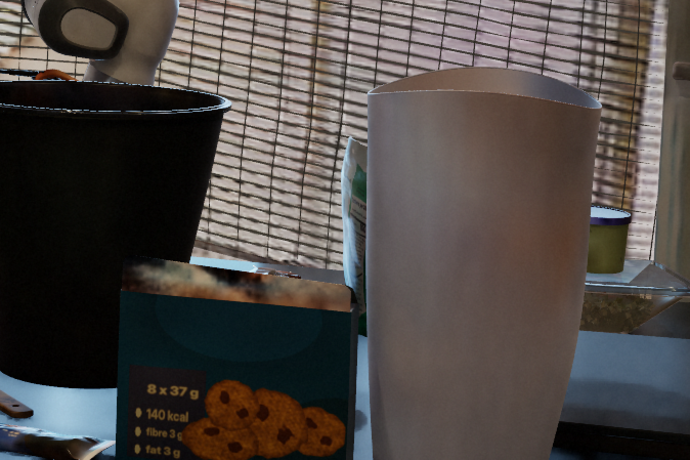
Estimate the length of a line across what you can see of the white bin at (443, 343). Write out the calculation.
True size ≈ 17.8 cm
Edge pixels: (365, 262), (587, 265)
Apparent size = √((587 - 365)² + (265 - 262)²) = 222 px
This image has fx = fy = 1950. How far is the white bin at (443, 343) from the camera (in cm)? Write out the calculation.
Distance = focal length × true size / apparent size = 1950 × 17.8 / 222 = 156.4 cm
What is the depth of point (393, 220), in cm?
155.8
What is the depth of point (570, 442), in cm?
170.3
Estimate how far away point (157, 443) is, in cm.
161.0
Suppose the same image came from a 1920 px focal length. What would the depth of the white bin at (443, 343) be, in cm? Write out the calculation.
Distance = focal length × true size / apparent size = 1920 × 17.8 / 222 = 153.9 cm
